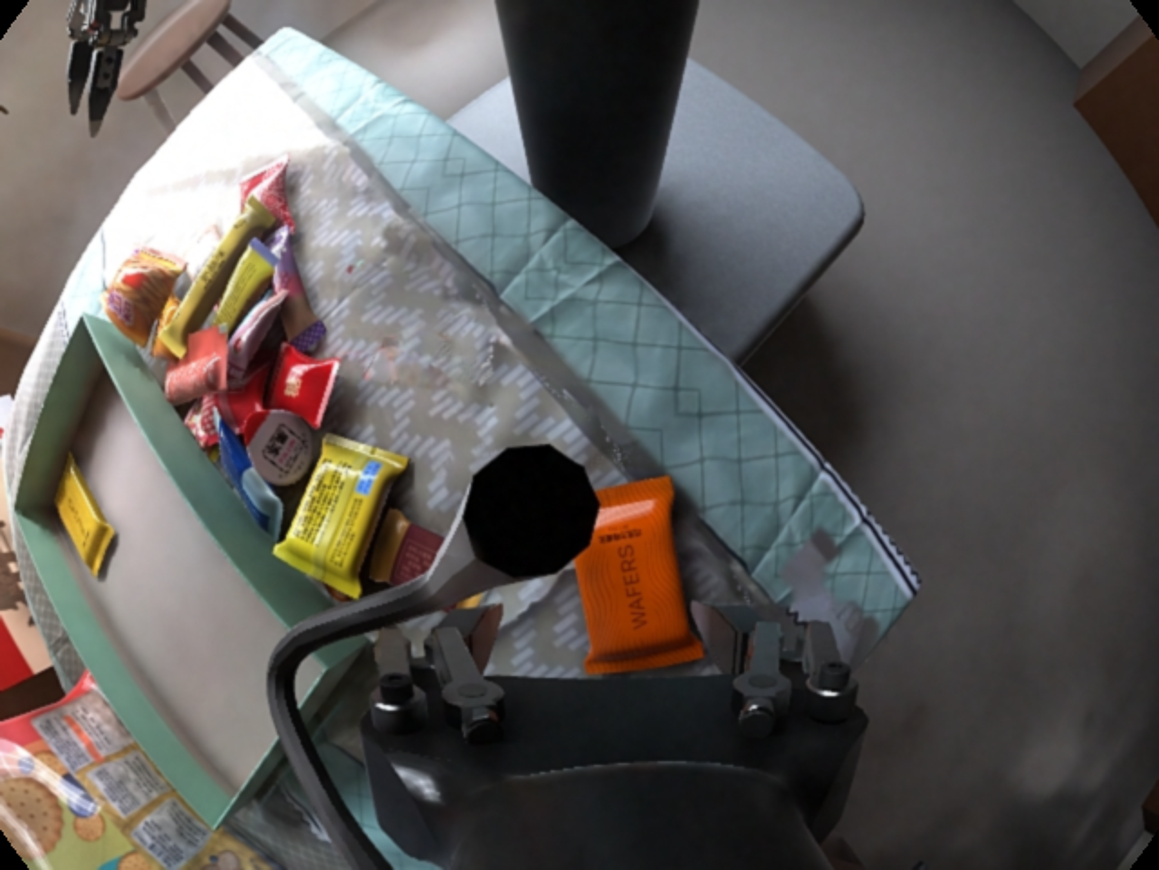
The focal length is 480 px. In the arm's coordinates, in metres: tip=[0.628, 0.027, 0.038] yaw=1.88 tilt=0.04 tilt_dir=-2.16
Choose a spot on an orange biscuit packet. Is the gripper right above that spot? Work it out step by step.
Orange biscuit packet: pixel (634, 571)
Going straight down, the gripper lands at: (596, 578)
Offset right in the image: about 0.020 m
Offset up in the image: about 0.003 m
Image right, in the arm's axes = (cos(yaw), sin(yaw)) = (cos(1.88), sin(1.88)) = (-0.304, 0.953)
Image up, in the arm's axes = (-sin(yaw), cos(yaw)) = (-0.953, -0.304)
Move = offset right * image right + offset up * image up = 0.020 * (-0.304, 0.953) + 0.003 * (-0.953, -0.304) = (-0.009, 0.018) m
New position = tip + move = (0.628, 0.027) + (-0.009, 0.018) = (0.619, 0.045) m
Distance to move = sqrt((-0.009)^2 + 0.018^2) = 0.02012 m
Lined up (within 0.02 m)? 0.02012 >= 0.02, so no
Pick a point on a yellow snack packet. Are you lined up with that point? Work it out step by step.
Yellow snack packet: pixel (346, 481)
Going straight down, the gripper lands at: (596, 578)
Offset right in the image: about -0.139 m
Offset up in the image: about 0.049 m
Image right, in the arm's axes = (cos(yaw), sin(yaw)) = (cos(1.88), sin(1.88)) = (-0.304, 0.953)
Image up, in the arm's axes = (-sin(yaw), cos(yaw)) = (-0.953, -0.304)
Move = offset right * image right + offset up * image up = -0.139 * (-0.304, 0.953) + 0.049 * (-0.953, -0.304) = (-0.004, -0.147) m
New position = tip + move = (0.628, 0.027) + (-0.004, -0.147) = (0.624, -0.120) m
Distance to move = sqrt((-0.004)^2 + (-0.147)^2) = 0.147 m
Lined up (within 0.02 m)? 0.147 >= 0.02, so no
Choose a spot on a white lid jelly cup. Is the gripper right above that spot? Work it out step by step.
White lid jelly cup: pixel (274, 430)
Going straight down, the gripper lands at: (596, 578)
Offset right in the image: about -0.190 m
Offset up in the image: about 0.078 m
Image right, in the arm's axes = (cos(yaw), sin(yaw)) = (cos(1.88), sin(1.88)) = (-0.304, 0.953)
Image up, in the arm's axes = (-sin(yaw), cos(yaw)) = (-0.953, -0.304)
Move = offset right * image right + offset up * image up = -0.190 * (-0.304, 0.953) + 0.078 * (-0.953, -0.304) = (-0.017, -0.205) m
New position = tip + move = (0.628, 0.027) + (-0.017, -0.205) = (0.611, -0.178) m
Distance to move = sqrt((-0.017)^2 + (-0.205)^2) = 0.206 m
Lined up (within 0.02 m)? 0.206 >= 0.02, so no
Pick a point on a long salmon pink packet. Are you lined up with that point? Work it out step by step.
Long salmon pink packet: pixel (210, 359)
Going straight down, the gripper lands at: (596, 578)
Offset right in the image: about -0.241 m
Offset up in the image: about 0.122 m
Image right, in the arm's axes = (cos(yaw), sin(yaw)) = (cos(1.88), sin(1.88)) = (-0.304, 0.953)
Image up, in the arm's axes = (-sin(yaw), cos(yaw)) = (-0.953, -0.304)
Move = offset right * image right + offset up * image up = -0.241 * (-0.304, 0.953) + 0.122 * (-0.953, -0.304) = (-0.043, -0.267) m
New position = tip + move = (0.628, 0.027) + (-0.043, -0.267) = (0.585, -0.240) m
Distance to move = sqrt((-0.043)^2 + (-0.267)^2) = 0.270 m
Lined up (within 0.02 m)? 0.270 >= 0.02, so no
